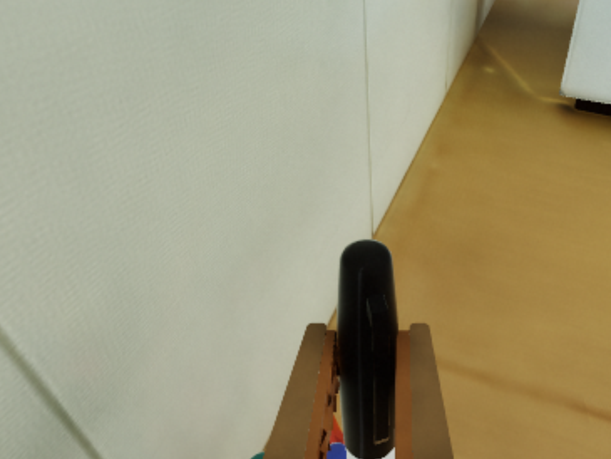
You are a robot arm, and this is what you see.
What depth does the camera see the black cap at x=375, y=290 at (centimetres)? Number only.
10.3
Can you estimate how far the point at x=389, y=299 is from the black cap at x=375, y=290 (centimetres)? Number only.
0.5
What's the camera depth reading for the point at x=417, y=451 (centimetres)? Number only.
9.1
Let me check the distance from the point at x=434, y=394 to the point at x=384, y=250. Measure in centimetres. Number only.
2.8
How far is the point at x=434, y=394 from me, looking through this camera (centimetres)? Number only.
10.0
